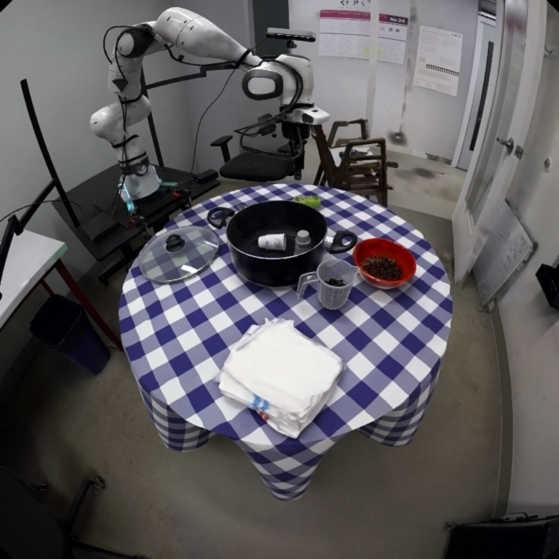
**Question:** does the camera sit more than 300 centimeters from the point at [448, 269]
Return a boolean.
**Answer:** false

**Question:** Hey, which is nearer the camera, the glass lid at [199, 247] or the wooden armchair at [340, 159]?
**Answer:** the glass lid

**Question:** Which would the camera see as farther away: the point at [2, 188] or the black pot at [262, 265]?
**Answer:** the point at [2, 188]

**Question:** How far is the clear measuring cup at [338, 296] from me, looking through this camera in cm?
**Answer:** 53.8 centimeters

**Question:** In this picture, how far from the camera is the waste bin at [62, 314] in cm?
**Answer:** 117.9 centimeters

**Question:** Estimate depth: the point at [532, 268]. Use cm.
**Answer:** 98.5 centimeters

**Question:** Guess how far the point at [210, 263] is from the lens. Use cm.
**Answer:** 70.5 centimeters

